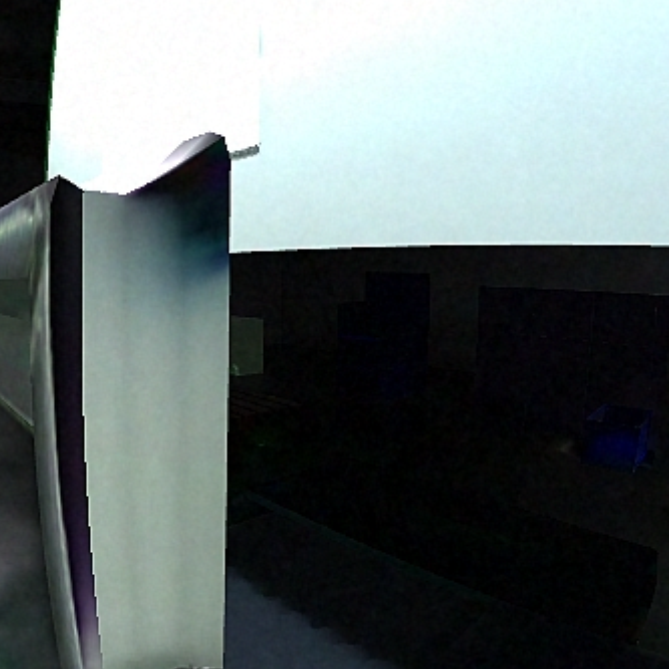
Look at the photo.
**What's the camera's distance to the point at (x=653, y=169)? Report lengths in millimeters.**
roughly 211 millimeters

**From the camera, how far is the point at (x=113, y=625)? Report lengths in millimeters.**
roughly 102 millimeters

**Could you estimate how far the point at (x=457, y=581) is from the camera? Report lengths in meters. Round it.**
roughly 0.81 meters

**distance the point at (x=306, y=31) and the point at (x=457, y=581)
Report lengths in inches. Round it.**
roughly 32 inches

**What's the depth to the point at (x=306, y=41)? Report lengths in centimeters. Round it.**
roughly 35 centimeters

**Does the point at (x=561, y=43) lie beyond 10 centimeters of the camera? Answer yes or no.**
yes

